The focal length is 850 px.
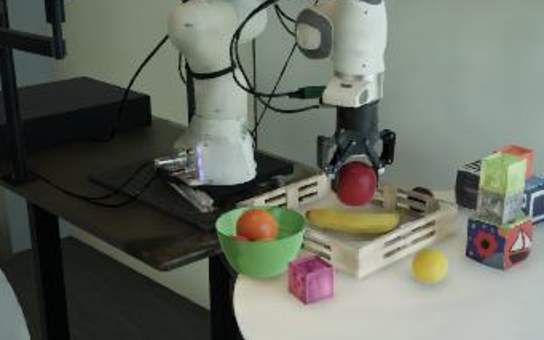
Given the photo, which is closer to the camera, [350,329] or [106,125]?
[350,329]

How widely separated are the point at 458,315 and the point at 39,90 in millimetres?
1602

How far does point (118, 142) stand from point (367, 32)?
3.461ft

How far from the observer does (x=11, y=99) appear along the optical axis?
76.11 inches

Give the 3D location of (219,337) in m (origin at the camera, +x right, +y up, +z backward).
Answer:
(-0.121, -0.385, -1.942)

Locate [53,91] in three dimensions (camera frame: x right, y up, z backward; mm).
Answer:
(-632, 226, -2467)

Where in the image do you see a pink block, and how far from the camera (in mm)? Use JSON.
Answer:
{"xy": [311, 272], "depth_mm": 1323}

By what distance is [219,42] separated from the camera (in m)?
1.704

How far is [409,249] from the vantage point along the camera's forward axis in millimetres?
1497

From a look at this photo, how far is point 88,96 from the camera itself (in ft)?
7.908

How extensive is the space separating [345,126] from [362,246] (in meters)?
0.217

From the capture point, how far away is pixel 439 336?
123.4 cm

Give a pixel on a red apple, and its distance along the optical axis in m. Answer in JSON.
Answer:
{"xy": [362, 192], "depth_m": 1.510}

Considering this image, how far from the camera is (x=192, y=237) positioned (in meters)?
1.674

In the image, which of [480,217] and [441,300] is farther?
[480,217]

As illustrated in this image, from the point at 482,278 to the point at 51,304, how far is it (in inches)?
63.70

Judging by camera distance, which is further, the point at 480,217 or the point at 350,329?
the point at 480,217

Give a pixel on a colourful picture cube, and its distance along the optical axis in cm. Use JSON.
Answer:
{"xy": [509, 238], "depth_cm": 141.5}

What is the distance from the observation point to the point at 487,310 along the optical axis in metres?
1.305

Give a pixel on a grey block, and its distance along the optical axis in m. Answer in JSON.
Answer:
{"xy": [495, 209], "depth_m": 1.428}

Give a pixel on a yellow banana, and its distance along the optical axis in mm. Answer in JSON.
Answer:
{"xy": [378, 219], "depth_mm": 1563}

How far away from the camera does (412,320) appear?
4.197 feet
